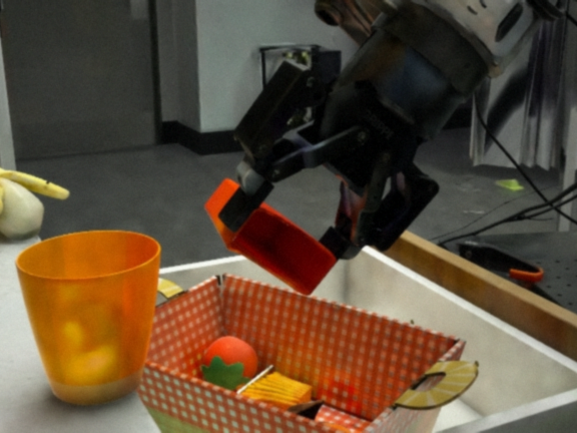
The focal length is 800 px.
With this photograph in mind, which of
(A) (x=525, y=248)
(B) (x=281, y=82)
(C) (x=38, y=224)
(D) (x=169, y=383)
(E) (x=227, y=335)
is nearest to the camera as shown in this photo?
(B) (x=281, y=82)

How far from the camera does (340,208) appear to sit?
0.54 metres

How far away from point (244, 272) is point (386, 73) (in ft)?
1.44

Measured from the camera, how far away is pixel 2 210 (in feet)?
2.33

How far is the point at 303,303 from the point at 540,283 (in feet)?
1.11

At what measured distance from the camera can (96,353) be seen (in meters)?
0.43

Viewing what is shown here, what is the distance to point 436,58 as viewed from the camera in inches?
18.25

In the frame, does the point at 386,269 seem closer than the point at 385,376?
No

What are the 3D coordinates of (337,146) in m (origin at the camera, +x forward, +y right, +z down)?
(0.479, 0.029, -0.042)

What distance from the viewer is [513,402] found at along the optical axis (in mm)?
697

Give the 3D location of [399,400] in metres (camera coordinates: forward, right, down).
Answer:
(0.566, 0.078, 0.130)

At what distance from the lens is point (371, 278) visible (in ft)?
2.90

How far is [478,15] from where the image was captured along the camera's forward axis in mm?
418

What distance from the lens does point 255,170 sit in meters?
0.47

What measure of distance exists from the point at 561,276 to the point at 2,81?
1491 millimetres

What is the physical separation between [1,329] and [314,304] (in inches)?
11.56
